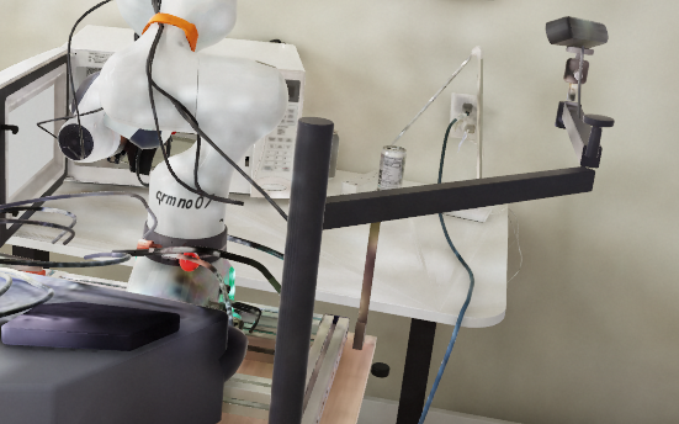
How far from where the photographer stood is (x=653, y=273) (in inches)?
89.90

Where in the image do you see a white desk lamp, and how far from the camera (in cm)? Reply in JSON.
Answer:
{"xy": [479, 53], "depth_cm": 195.6}

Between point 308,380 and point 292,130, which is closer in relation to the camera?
point 308,380

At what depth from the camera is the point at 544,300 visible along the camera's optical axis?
2354 millimetres

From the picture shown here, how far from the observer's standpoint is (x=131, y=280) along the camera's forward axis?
3.992 feet

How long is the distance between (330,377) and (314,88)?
1.215m

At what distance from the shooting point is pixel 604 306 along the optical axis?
2.332m

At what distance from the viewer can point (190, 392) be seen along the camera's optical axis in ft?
3.443

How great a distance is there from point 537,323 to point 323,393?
4.477ft

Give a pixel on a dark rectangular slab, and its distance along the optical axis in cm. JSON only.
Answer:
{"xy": [53, 326], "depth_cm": 94.8}

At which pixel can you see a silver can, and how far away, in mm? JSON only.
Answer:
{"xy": [388, 180], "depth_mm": 1954}

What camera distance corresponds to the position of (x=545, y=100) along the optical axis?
2.196m

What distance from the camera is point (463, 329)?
2.417 metres

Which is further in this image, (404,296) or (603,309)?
(603,309)

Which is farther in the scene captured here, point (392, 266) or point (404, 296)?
point (392, 266)

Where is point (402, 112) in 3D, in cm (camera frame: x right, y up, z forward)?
(16.2, 25.6, 226.4)

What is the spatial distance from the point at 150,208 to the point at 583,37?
25.06 inches

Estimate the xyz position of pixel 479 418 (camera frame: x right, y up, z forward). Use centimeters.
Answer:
(39.5, -58.1, 247.1)

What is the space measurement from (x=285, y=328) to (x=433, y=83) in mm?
1524

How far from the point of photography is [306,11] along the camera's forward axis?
7.302ft
